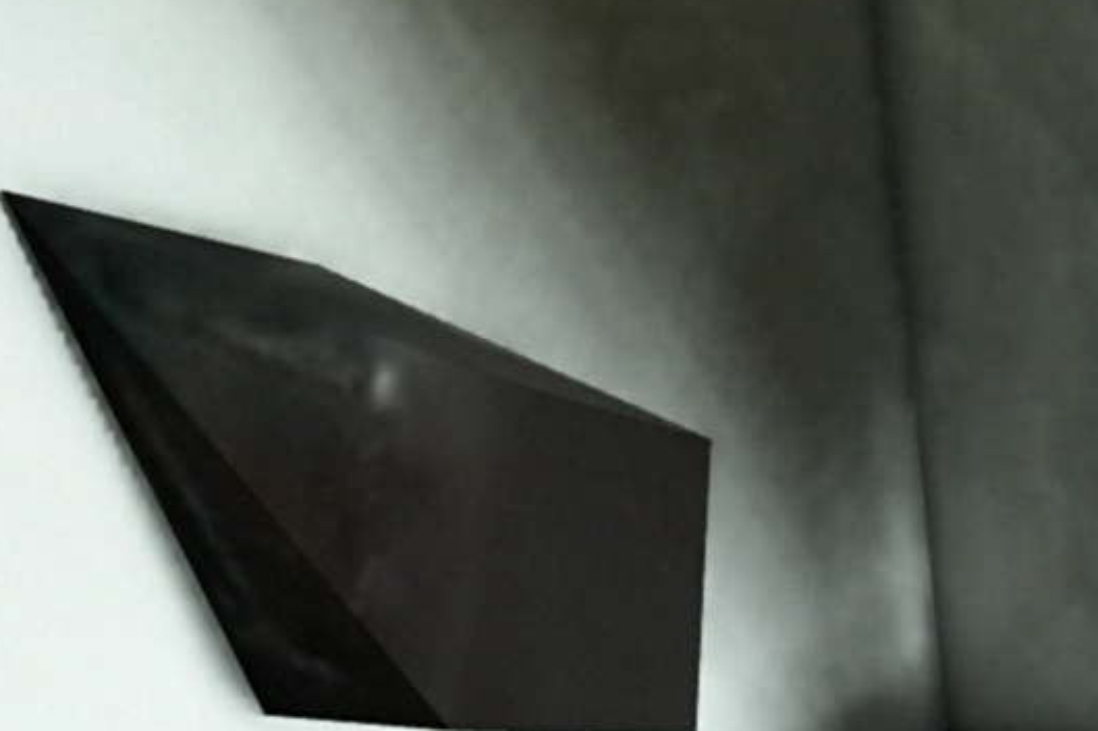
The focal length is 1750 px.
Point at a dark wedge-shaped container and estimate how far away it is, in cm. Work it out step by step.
Location: (524, 565)
Opposite edges: (288, 718), (388, 295)
Apparent size = √((388 − 288)² + (718 − 295)²) = 435 px
Real size ≈ 7.7 cm
Depth = focal length × real size / apparent size = 1750 × 7.7 / 435 = 31.0 cm
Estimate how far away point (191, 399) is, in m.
0.281
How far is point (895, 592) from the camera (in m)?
0.539
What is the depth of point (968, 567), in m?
0.552
